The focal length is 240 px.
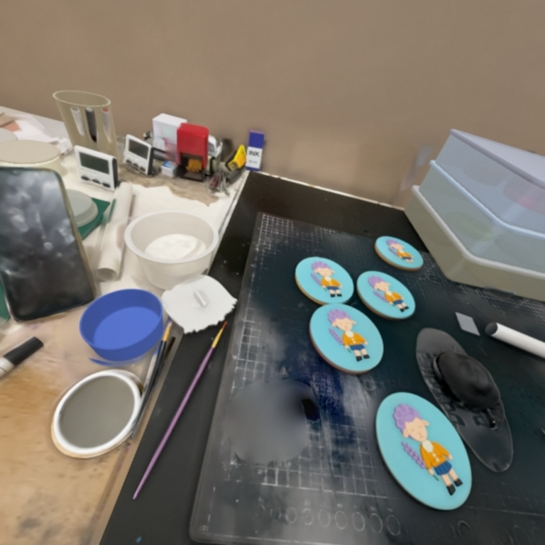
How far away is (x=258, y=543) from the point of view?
0.175m

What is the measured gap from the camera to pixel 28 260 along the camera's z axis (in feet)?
0.869

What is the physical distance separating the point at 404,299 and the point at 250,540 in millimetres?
349

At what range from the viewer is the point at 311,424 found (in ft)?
0.782

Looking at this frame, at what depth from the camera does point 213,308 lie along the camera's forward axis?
30.3cm

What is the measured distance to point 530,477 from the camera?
250 millimetres

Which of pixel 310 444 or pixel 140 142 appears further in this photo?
pixel 140 142

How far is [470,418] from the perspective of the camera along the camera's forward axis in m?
0.279

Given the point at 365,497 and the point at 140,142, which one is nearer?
the point at 365,497

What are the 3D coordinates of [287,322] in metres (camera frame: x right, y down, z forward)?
(0.019, 0.066, 0.317)

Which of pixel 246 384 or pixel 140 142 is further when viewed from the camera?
pixel 140 142

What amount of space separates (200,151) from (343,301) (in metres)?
0.430

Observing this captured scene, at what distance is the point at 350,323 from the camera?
0.324m

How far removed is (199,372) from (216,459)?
76 millimetres

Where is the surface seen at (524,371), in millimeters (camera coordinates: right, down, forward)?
(369, 145, 352)

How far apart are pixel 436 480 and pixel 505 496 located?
3.19 inches

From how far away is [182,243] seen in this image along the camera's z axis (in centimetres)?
35.6

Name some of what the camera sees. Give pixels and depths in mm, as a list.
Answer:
- red stamp [194, 145]: 505 mm
- turquoise character disc [443, 465]: 229 mm
- translucent storage box [439, 248]: 504 mm
